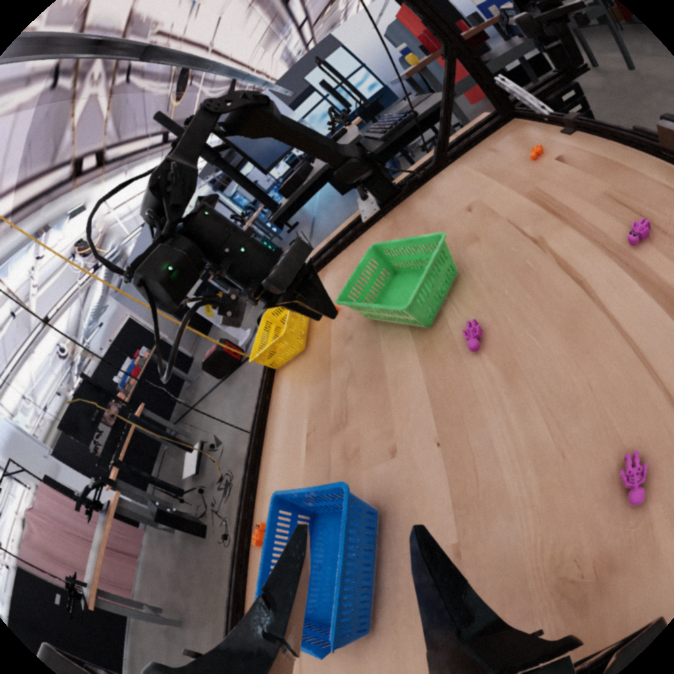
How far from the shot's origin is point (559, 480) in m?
0.16

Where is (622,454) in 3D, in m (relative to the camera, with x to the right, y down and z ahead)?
(0.193, 0.079, 0.128)

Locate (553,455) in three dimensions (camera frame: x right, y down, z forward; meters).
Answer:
(0.158, 0.086, 0.170)

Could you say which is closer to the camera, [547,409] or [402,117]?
[547,409]

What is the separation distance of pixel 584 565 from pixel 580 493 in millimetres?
52

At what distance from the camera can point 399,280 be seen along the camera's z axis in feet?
1.47

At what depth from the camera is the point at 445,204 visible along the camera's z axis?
1.569 ft

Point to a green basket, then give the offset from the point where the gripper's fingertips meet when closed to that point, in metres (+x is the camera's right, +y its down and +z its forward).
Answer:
(422, 301), offset (0.086, -0.116, 0.223)

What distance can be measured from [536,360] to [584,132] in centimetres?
41.3

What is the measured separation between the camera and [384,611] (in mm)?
179

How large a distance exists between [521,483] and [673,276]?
8.75 inches

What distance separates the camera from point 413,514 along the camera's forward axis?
22.7 centimetres

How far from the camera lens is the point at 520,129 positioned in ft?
1.39

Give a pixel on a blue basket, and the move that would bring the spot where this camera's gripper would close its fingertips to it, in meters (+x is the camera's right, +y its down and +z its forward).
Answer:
[340,560], offset (-0.006, 0.089, 0.081)

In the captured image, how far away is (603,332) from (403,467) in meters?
0.22

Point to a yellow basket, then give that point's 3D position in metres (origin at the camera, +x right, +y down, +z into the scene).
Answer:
(289,345), at (-0.086, 0.015, 0.538)

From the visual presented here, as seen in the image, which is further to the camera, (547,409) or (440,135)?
(440,135)

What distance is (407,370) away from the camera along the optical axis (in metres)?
0.34

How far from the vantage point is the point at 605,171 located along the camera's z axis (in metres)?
0.23

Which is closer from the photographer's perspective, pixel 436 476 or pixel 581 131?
pixel 436 476

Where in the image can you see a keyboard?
(381,134)
